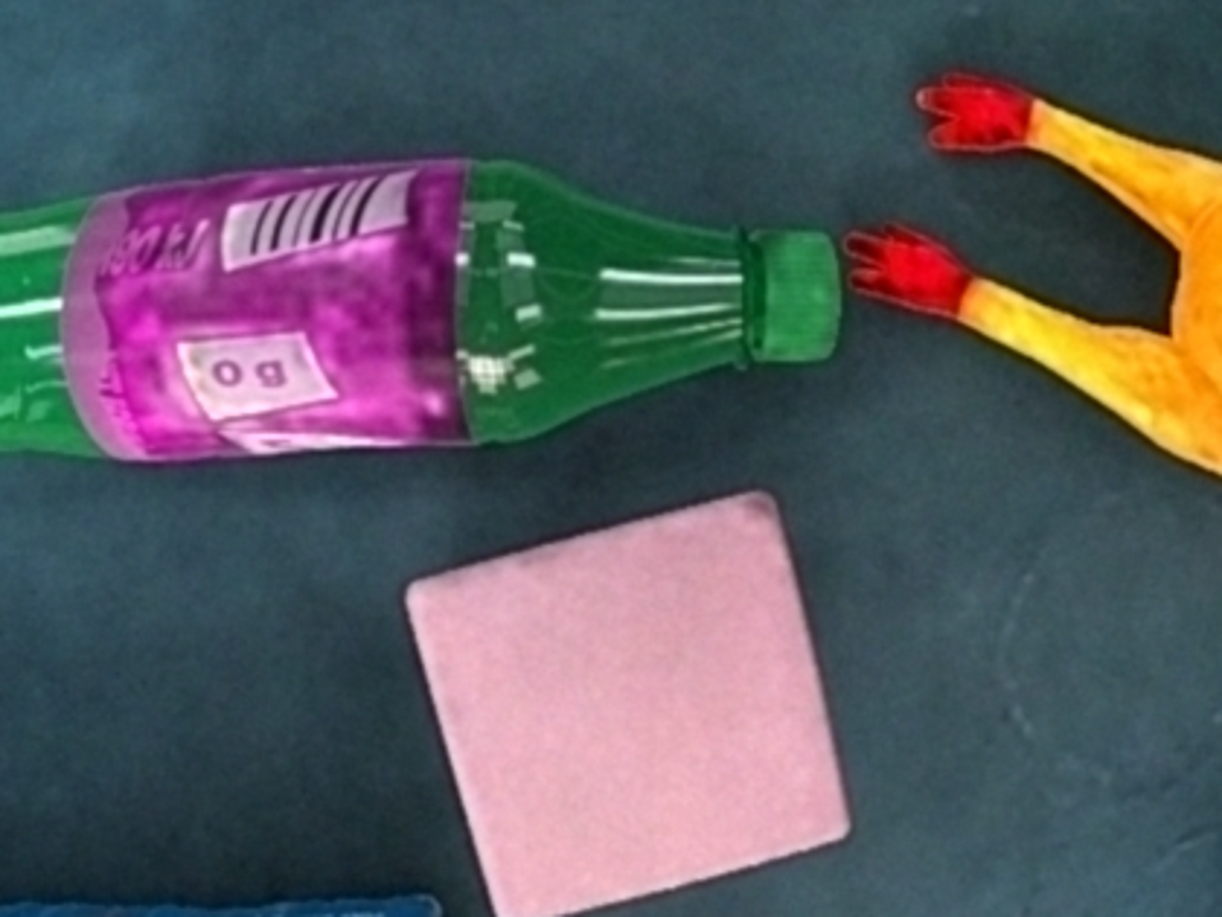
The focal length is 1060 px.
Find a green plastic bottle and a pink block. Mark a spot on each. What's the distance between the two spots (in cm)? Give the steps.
Green plastic bottle: at (466, 275), depth ≈ 19.5 cm
Pink block: at (554, 673), depth ≈ 18.7 cm
Offset in the image plane ≈ 7.5 cm
Depth offset = 19.5 − 18.7 = 0.8 cm
Total distance = √(offset in the image plane² + depth offset²) = √(7.5² + 0.8²) = 7.5 cm
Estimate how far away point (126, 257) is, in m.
0.195
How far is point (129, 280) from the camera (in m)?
0.194
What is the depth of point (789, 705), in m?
0.187
